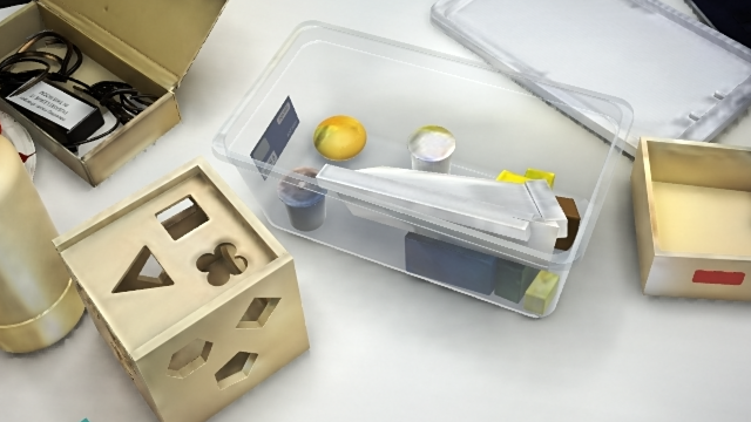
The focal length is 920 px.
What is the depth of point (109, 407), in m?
0.79
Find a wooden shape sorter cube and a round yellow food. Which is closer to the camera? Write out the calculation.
Wooden shape sorter cube: pixel (215, 360), depth ≈ 72.3 cm
Round yellow food: pixel (329, 138), depth ≈ 92.6 cm
Depths: 72.3 < 92.6
Closer: wooden shape sorter cube
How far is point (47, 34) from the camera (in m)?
1.09
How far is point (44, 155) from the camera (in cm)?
99.2
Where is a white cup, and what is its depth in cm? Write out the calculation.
Position in the image: (428, 144)
Endpoints: (407, 145), (452, 151)
Size in pixels = sqrt((452 - 407)^2 + (151 - 145)^2) = 45 px
Actual size ≈ 4.3 cm
Distance = focal length * actual size / size in pixels = 920 * 4.3 / 45 = 87.9 cm
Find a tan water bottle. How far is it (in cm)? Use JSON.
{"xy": [0, 280], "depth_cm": 74.6}
